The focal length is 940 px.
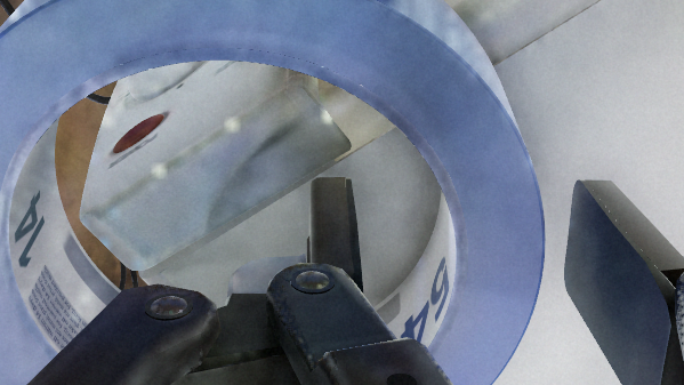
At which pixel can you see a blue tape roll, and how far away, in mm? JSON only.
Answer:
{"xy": [166, 8], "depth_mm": 138}

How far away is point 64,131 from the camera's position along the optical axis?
40.5cm

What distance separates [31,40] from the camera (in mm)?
141

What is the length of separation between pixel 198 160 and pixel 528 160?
6.6 cm

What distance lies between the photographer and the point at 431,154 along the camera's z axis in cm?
15.0

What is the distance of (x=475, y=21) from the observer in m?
0.17

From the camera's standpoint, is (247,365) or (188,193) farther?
(188,193)

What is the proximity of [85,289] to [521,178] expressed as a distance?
0.09 metres

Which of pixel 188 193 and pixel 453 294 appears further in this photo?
pixel 188 193

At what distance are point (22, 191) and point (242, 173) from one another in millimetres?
42

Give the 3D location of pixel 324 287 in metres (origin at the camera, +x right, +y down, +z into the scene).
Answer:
(-0.002, 0.012, 0.122)

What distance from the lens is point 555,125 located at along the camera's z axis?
0.18 m

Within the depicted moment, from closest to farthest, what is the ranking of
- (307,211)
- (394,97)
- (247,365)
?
(247,365)
(394,97)
(307,211)

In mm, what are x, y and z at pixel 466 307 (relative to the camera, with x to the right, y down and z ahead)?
(22, 20, 166)

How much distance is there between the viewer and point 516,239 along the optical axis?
0.16 metres

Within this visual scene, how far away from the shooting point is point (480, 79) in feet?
0.47

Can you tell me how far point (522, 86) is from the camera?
173 mm

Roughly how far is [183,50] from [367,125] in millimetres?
48
